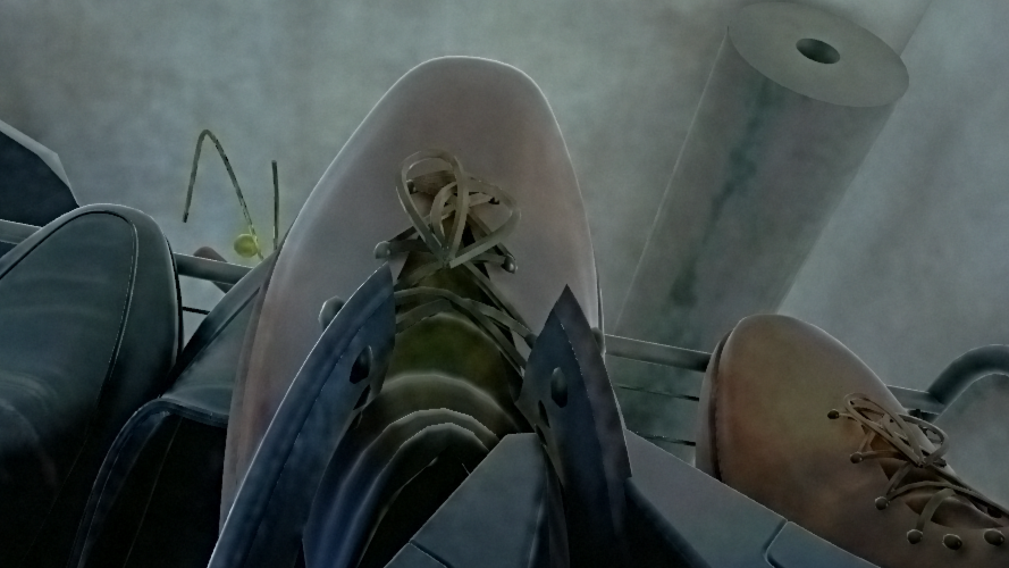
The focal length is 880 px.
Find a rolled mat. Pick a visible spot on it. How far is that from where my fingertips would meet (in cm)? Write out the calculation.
Where the fingertips would meet: at (559, 473), depth ≈ 11.0 cm
Rolled mat: at (797, 149), depth ≈ 53.6 cm
Ahead = object depth − fingertip depth = 53.6 − 11.0 = 42.6 cm
Right of the fingertips ≈ 17.9 cm
Down from the fingertips ≈ -9.5 cm
Straight-line distance = √(ahead² + right² + down²) = √(42.6² + 17.9² + (-9.5)²) = 47.2 cm
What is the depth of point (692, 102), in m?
0.667
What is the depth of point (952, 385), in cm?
46.5
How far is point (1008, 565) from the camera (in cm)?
23.6
